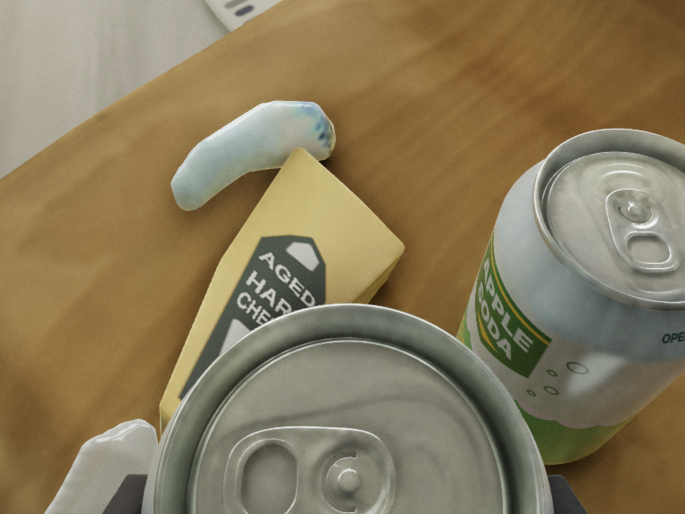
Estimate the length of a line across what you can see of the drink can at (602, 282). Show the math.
Physical span ≈ 6.4 cm
Edges: (514, 184), (683, 372)
Apparent span = √((683 − 514)² + (372 − 184)²) = 253 px
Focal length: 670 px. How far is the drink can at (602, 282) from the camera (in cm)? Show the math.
Distance = focal length × physical span ÷ apparent span = 670 × 6.4 ÷ 253 = 16.9 cm
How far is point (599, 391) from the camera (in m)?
0.182
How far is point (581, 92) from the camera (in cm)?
34.3
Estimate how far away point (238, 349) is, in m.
0.105
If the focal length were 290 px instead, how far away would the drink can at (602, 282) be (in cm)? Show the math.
Distance = focal length × physical span ÷ apparent span = 290 × 6.4 ÷ 253 = 7.3 cm
